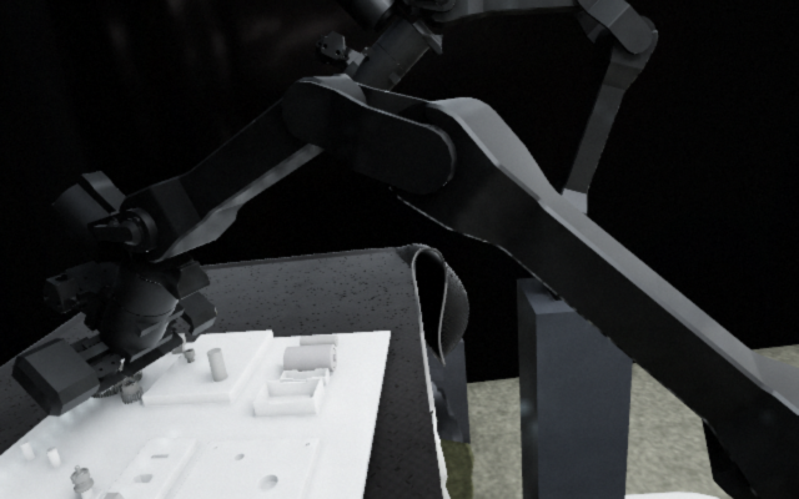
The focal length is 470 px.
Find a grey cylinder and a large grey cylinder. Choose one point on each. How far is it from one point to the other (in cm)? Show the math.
Grey cylinder: at (215, 352), depth ≈ 54.7 cm
Large grey cylinder: at (318, 358), depth ≈ 56.0 cm
Offset in the image plane ≈ 11.8 cm
Depth offset = 56.0 - 54.7 = 1.3 cm
Total distance = √(offset in the image plane² + depth offset²) = √(11.8² + 1.3²) = 11.9 cm
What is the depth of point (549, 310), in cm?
69.4
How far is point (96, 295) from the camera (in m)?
0.445
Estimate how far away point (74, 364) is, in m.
0.425
